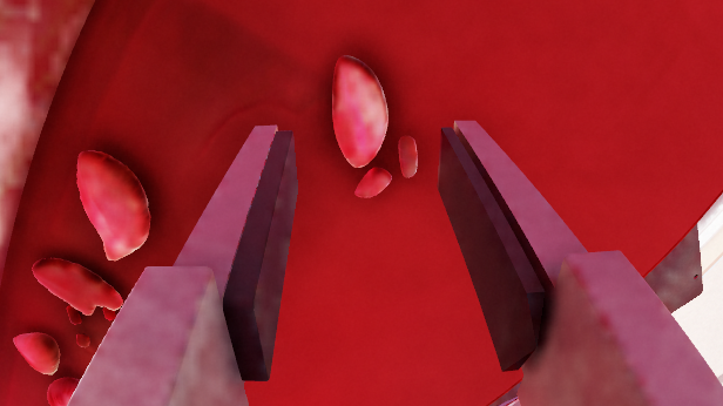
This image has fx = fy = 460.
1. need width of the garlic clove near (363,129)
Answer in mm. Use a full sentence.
The real width of the garlic clove near (363,129) is roughly 13mm.
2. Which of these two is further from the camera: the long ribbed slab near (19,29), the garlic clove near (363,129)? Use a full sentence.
Of the long ribbed slab near (19,29) and the garlic clove near (363,129), the more remote from the camera is the garlic clove.
